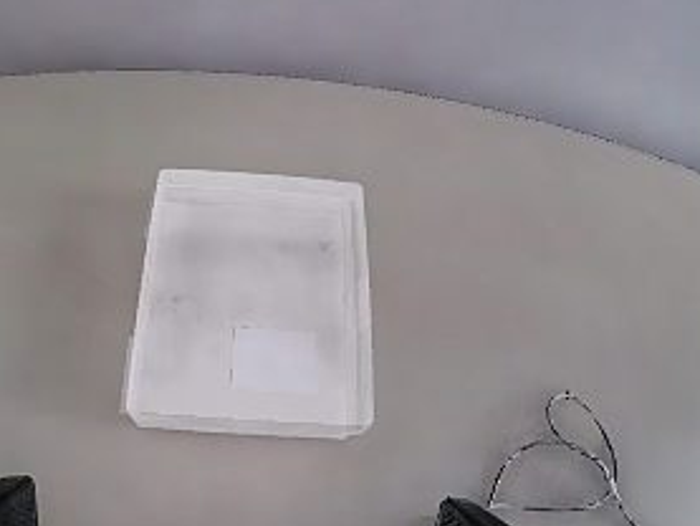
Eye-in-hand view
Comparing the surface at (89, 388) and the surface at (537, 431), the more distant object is the surface at (537, 431).
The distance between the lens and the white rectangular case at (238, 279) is 199 millimetres.
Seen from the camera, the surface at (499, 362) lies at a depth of 241 millimetres.
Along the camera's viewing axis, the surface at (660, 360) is 269 millimetres out.
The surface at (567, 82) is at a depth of 307 millimetres.
